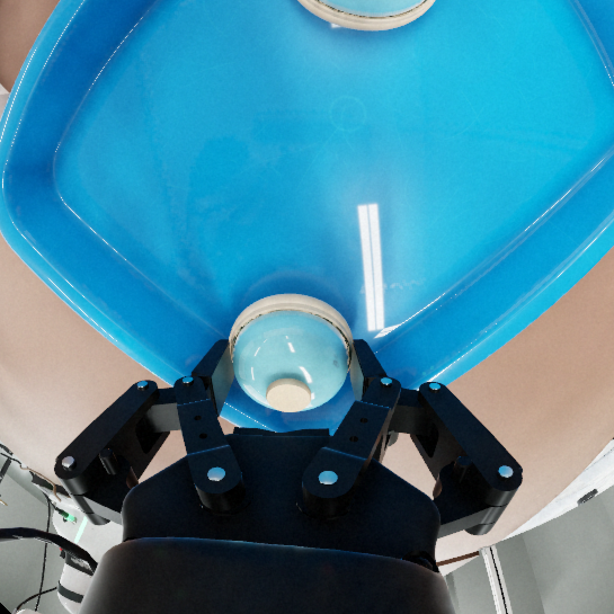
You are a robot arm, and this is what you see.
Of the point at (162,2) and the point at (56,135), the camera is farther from the point at (56,135).
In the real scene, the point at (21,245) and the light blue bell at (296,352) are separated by 0.15 meters, point to point.
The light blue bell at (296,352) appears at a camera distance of 0.13 meters.
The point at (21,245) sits 0.11 meters from the camera.
